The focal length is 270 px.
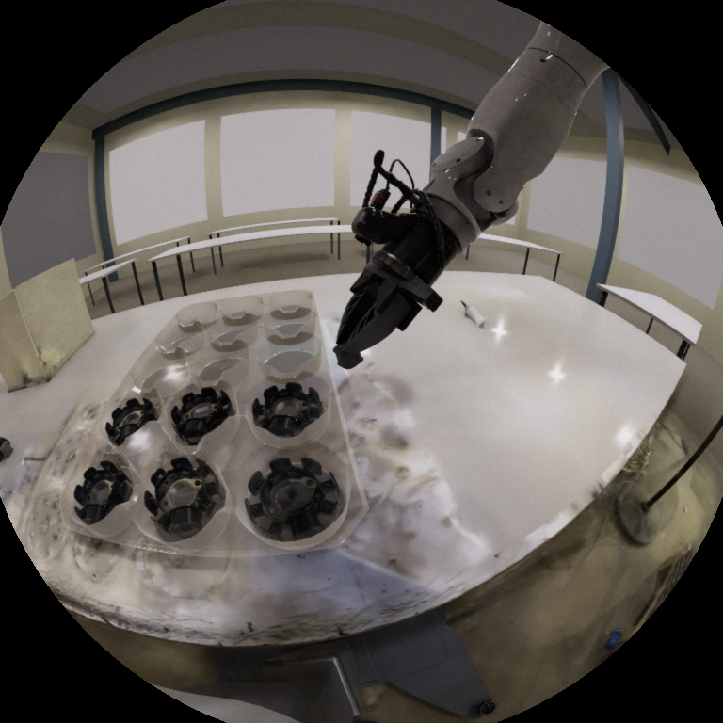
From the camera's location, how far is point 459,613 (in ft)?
1.938

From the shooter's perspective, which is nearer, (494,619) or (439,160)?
(439,160)

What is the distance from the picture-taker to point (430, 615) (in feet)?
1.868

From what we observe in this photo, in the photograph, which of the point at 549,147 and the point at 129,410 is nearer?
the point at 549,147

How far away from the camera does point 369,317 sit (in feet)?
0.864

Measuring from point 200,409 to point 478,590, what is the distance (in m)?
1.078

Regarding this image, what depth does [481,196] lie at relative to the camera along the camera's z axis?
0.219 m

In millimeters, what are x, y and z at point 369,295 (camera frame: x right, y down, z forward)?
(9, -75, 294)

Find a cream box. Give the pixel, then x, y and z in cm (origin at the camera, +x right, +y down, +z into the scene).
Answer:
(63,332), at (-80.7, -7.8, 38.7)

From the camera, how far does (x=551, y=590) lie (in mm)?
573

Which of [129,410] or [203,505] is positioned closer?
[203,505]

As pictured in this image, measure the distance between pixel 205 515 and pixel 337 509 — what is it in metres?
0.115

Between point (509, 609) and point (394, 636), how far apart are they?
1.464ft

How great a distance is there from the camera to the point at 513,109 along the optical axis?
0.455 ft

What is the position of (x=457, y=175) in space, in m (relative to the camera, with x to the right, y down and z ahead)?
(0.098, -0.190, 0.214)

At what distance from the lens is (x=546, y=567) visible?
2.193ft

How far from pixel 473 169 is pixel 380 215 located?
0.114 meters

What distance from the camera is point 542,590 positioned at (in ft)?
1.921
